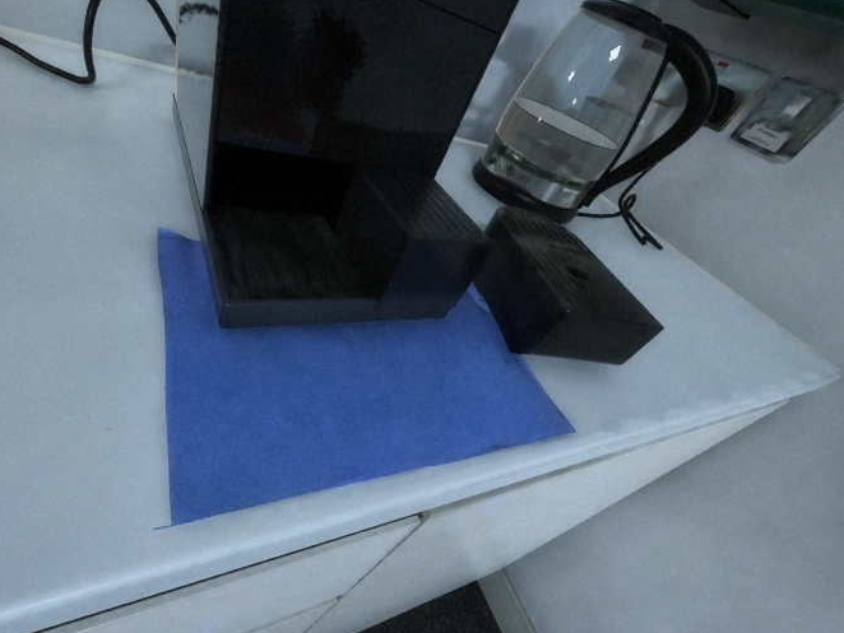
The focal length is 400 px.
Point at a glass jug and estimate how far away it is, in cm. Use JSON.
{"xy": [587, 108], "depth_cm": 48.4}
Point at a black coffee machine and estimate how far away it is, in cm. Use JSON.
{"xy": [291, 167], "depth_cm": 33.7}
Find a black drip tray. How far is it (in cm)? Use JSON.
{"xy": [546, 301], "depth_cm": 28.7}
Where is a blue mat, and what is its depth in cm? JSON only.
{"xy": [375, 419], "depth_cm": 22.8}
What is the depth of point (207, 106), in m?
0.24
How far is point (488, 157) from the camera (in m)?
0.58
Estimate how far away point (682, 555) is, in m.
0.69
